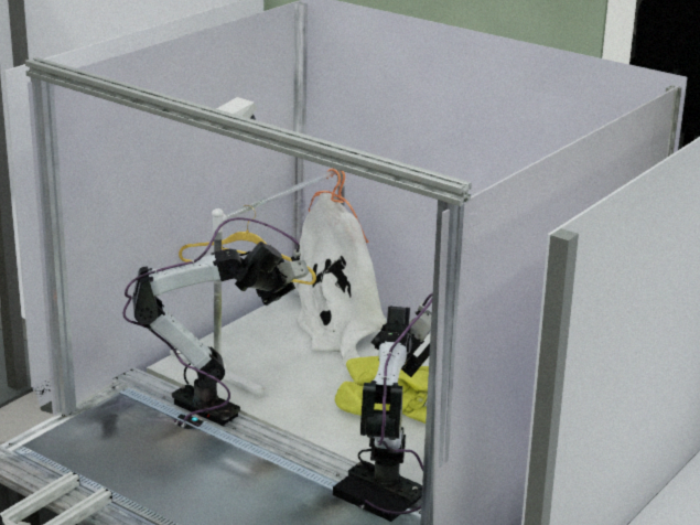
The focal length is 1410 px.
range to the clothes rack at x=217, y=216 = 3.9 m
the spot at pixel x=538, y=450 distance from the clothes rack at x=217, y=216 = 1.3 m
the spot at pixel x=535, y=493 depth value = 2.9 m
